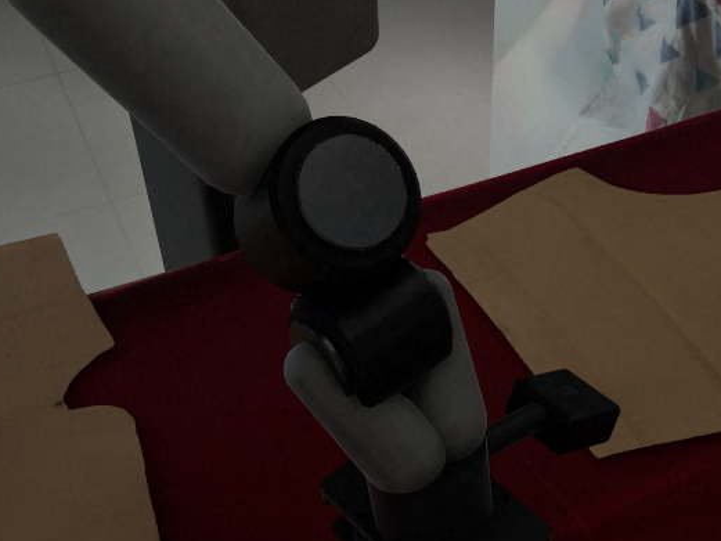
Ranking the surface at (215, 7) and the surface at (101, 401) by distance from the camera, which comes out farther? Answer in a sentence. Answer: It would be the surface at (101, 401).
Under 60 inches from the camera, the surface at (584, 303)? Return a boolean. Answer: True
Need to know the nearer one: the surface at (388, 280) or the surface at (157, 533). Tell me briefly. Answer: Looks like the surface at (388, 280).
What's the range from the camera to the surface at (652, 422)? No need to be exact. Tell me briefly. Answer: Approximately 29 inches.
